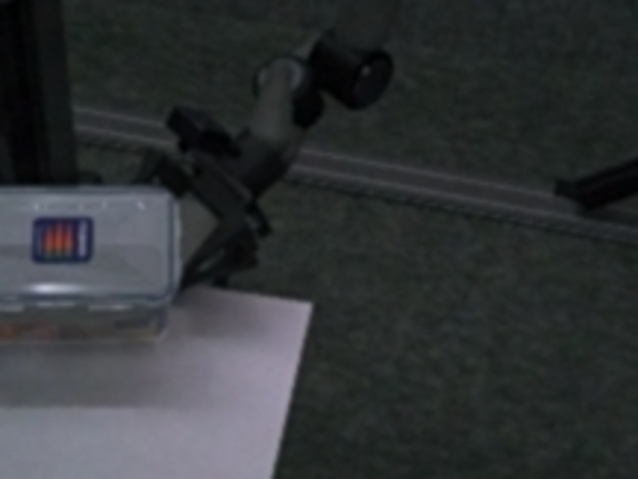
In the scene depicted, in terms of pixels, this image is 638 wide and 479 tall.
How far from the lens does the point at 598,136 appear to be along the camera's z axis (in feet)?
7.70

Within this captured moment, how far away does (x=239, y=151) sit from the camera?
1.22 m

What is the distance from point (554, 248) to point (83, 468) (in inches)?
46.70

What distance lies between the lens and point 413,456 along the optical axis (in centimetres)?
189.9

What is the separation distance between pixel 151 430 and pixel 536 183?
123.0cm

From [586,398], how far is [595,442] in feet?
0.24

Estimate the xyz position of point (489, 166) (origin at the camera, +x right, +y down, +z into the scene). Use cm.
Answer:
(27.8, -12.0, 228.7)

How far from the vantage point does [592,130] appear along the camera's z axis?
2.36 m

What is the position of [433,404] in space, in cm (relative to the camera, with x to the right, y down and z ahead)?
(16.0, 22.9, 196.0)

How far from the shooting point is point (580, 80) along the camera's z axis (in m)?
2.44

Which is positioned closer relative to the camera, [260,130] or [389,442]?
[260,130]

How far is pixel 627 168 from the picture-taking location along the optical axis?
2.13 m

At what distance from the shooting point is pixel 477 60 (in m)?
2.46

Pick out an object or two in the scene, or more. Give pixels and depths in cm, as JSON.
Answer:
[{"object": "clear plastic food box", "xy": [160, 315], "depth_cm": 116.3}]

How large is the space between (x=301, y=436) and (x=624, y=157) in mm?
779

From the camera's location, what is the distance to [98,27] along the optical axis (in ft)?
8.11
